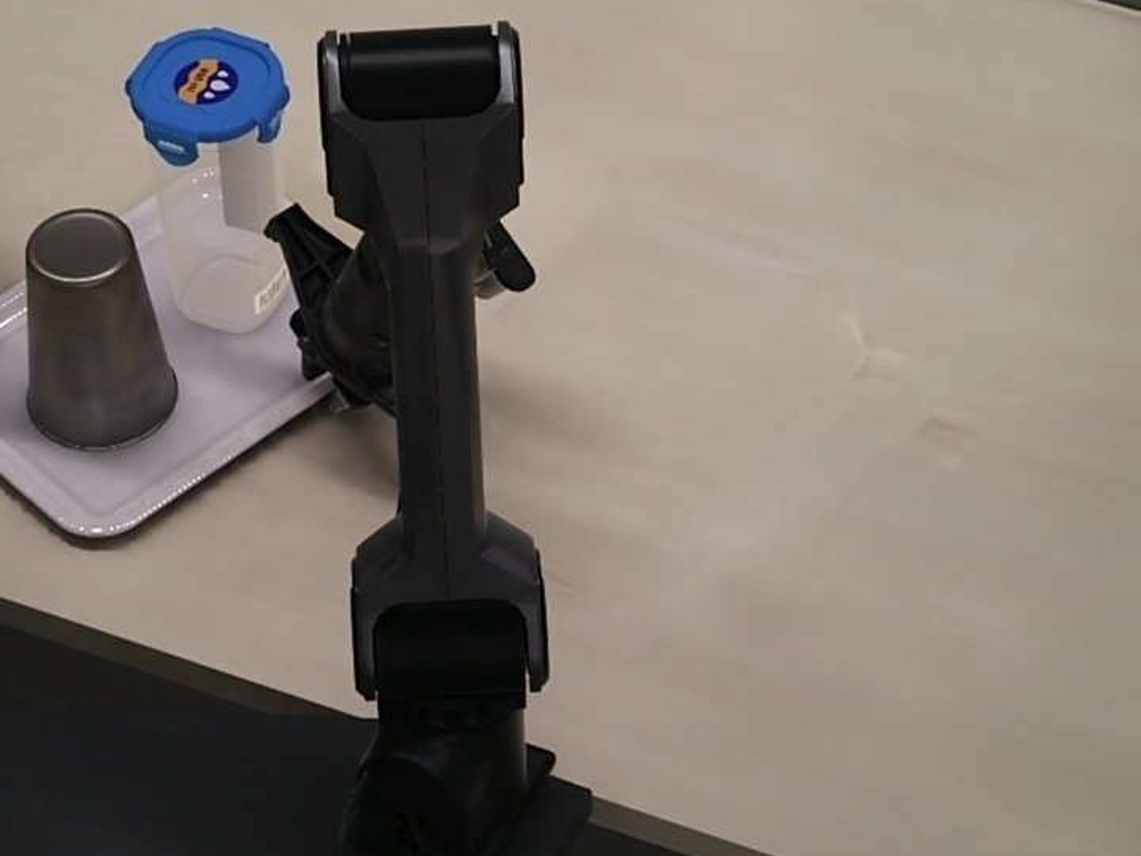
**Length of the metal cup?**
0.14 meters.

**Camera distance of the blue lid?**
2.73 meters.

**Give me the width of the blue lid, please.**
0.09 meters.

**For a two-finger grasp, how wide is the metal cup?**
0.08 meters.

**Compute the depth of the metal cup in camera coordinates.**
2.69 meters.

